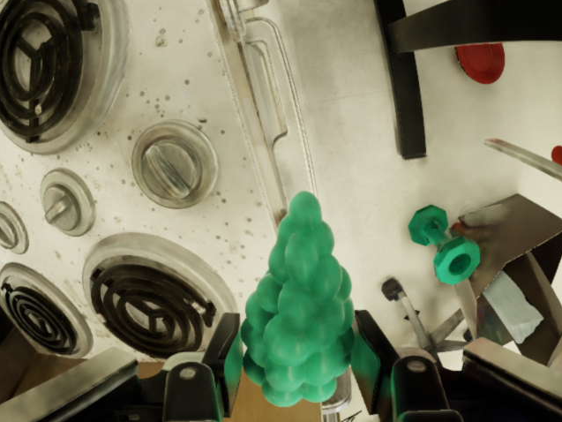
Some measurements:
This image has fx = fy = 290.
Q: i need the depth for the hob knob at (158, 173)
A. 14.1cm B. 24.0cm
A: A. 14.1cm
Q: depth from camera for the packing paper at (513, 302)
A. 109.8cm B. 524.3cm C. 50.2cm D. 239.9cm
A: C. 50.2cm
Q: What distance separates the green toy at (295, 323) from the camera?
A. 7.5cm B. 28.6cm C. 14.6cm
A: A. 7.5cm
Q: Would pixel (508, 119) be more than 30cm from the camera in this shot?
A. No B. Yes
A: B. Yes
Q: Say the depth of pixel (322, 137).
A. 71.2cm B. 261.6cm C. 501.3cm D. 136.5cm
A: A. 71.2cm
